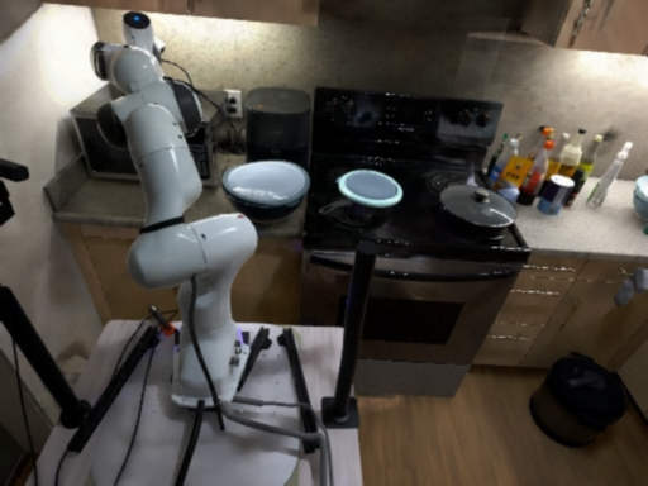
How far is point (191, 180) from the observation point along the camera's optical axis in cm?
77.9

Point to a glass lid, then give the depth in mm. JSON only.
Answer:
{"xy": [457, 203], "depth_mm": 1360}

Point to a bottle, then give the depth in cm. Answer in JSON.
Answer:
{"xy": [538, 167], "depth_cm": 156.3}

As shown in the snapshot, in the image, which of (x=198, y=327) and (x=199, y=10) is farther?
(x=199, y=10)

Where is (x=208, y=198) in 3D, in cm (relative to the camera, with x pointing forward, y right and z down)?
(152.2, -43.9, -17.1)

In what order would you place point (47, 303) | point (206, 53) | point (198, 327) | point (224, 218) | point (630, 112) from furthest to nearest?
point (630, 112) > point (206, 53) > point (47, 303) > point (198, 327) > point (224, 218)

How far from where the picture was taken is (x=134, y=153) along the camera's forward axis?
0.764 meters

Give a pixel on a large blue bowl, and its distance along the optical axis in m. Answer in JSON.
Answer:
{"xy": [270, 213], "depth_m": 1.312}

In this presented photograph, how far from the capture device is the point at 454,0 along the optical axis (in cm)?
147.7

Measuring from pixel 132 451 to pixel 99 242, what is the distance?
869 mm

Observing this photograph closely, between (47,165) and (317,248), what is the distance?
3.072ft

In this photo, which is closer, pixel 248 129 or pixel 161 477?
pixel 161 477

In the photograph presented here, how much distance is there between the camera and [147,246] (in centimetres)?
72.9

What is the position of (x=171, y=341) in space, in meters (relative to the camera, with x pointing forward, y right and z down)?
(1.086, -0.413, 0.266)

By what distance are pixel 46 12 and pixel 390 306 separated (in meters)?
1.506

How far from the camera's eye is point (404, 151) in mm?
1724

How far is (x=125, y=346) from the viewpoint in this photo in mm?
1060

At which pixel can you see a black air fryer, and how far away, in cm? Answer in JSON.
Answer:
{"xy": [290, 113], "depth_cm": 147.6}

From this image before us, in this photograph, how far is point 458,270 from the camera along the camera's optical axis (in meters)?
1.372

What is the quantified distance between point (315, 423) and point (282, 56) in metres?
1.362

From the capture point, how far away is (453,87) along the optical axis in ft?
5.490
